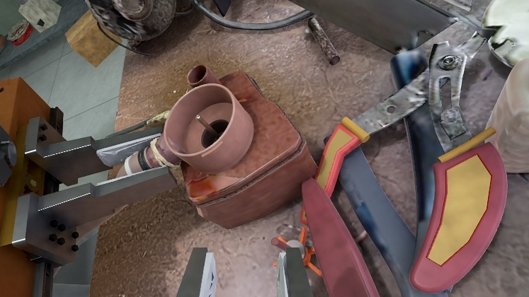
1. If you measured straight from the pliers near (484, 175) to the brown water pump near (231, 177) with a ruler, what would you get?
Approximately 117 millimeters.
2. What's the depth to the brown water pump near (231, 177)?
The brown water pump near (231, 177) sits about 159 millimeters away.
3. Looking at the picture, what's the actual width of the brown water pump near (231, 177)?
Best guess: 68 millimeters.
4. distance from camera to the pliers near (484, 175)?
It's 133 millimeters away.
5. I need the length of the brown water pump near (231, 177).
I'd put the brown water pump near (231, 177) at 99 millimeters.
